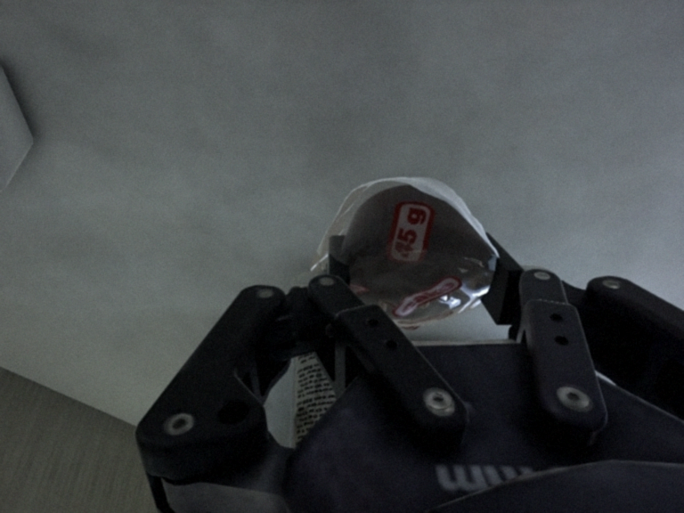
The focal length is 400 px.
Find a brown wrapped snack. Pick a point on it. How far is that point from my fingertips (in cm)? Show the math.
Where the fingertips would meet: at (404, 251), depth ≈ 17.4 cm
Brown wrapped snack: at (416, 231), depth ≈ 12.8 cm
Forward = object depth - fingertip depth = 12.8 - 17.4 = -4.6 cm
Right of the fingertips ≈ -0.3 cm
Down from the fingertips ≈ -0.6 cm
Straight-line distance = √(forward² + right² + down²) = √((-4.6)² + (-0.3)² + (-0.6)²) = 4.6 cm
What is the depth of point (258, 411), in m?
0.08
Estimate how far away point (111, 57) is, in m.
0.15
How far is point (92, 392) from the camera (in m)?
0.44
